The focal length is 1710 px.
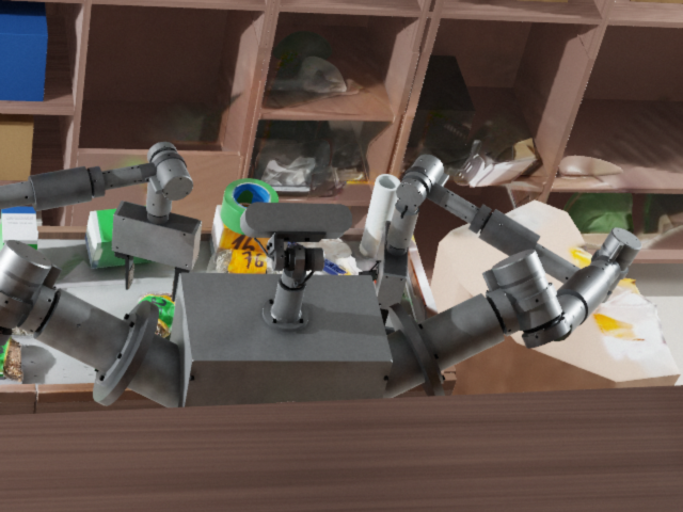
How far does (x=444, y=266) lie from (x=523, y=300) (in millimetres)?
1183

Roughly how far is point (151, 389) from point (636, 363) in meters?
1.468

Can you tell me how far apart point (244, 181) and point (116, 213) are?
0.355 metres

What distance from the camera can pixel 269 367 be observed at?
2.433m

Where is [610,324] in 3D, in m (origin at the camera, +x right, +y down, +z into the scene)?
(0.588, 0.150, 3.722)

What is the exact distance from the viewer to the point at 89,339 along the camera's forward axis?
2460 mm

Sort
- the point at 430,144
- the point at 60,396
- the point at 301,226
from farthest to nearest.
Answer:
the point at 430,144 → the point at 60,396 → the point at 301,226

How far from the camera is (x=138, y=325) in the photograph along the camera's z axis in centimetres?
248.3

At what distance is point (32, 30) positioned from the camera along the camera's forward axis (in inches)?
156.48

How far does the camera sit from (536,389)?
3.690 meters

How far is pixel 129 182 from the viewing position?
2.836 meters

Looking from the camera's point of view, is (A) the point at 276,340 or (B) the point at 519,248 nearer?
(A) the point at 276,340

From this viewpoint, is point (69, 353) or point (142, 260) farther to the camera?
point (142, 260)

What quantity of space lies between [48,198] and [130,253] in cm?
27.3

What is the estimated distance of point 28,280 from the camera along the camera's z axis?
95.28 inches

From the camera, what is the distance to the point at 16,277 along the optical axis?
241.4cm

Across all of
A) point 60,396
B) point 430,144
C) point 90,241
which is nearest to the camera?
point 60,396

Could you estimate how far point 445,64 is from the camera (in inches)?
181.54

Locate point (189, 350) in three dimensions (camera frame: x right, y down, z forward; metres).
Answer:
(-0.216, 0.134, 2.424)

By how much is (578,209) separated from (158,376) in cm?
248.9

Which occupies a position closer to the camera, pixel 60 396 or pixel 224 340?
pixel 224 340

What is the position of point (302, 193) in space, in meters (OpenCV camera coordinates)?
(-0.101, -0.162, 4.427)

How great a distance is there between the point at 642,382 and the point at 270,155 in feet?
4.262
